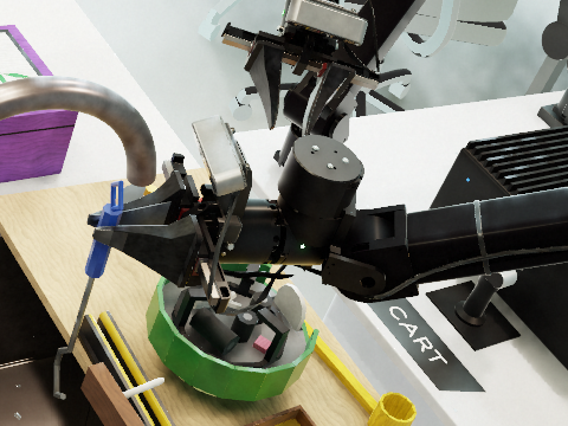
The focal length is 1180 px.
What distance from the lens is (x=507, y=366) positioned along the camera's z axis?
1420 mm

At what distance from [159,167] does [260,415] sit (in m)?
0.382

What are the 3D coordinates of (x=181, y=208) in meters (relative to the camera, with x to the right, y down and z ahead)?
(-0.087, -0.004, 1.002)

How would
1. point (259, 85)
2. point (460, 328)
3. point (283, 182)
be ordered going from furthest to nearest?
point (460, 328), point (259, 85), point (283, 182)

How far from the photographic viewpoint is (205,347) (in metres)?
1.104

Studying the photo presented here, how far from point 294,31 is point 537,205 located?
1.107 ft

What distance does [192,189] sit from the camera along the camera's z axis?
1003mm

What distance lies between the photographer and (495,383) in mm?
1387

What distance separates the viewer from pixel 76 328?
3.407ft

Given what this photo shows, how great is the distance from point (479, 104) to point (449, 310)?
0.543 meters

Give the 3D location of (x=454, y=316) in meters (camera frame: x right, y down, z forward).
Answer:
(0.211, 0.128, 1.452)

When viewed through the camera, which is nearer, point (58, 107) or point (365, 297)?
point (58, 107)

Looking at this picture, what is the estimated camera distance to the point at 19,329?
1.334 meters

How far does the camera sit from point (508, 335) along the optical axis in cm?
145.9

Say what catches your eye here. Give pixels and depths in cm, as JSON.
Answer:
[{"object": "black cylinder", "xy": [212, 334], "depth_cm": 109.6}, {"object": "brazier", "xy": [238, 379], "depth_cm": 107.0}, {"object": "ladle", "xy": [405, 408], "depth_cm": 116.5}, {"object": "hook", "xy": [97, 260], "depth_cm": 98.2}]

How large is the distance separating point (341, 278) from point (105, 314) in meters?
0.244

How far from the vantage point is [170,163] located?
105.1 centimetres

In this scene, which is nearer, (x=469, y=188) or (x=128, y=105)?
(x=128, y=105)
